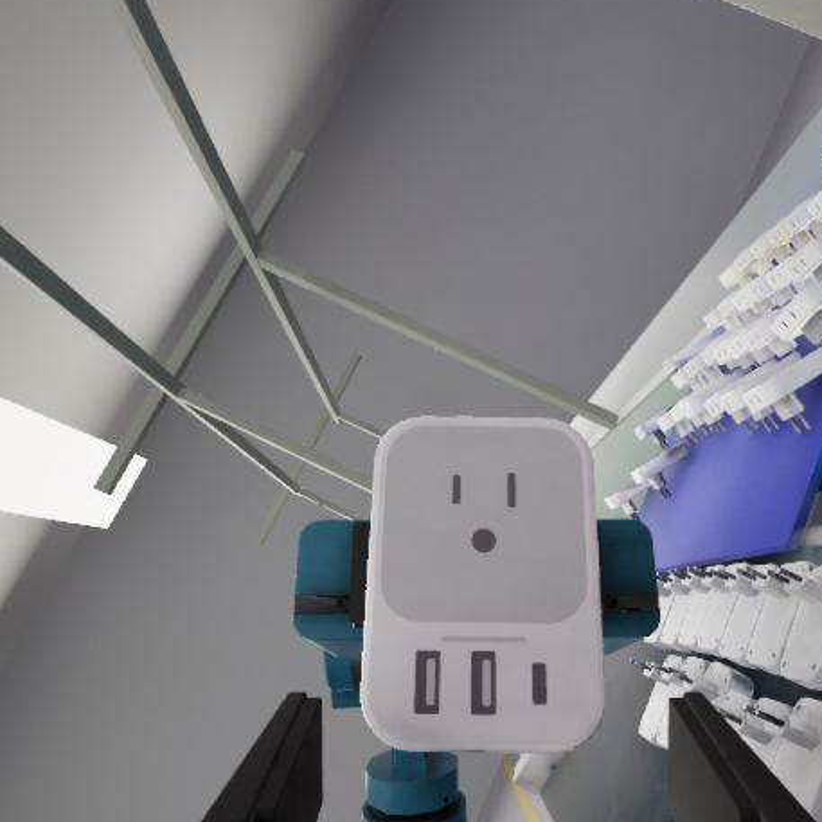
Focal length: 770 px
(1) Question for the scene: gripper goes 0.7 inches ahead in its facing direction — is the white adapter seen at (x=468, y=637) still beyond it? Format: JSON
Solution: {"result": true}
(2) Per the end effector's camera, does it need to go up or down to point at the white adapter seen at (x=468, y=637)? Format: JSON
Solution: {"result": "up"}
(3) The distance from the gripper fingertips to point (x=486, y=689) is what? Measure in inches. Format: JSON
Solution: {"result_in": 1.1}
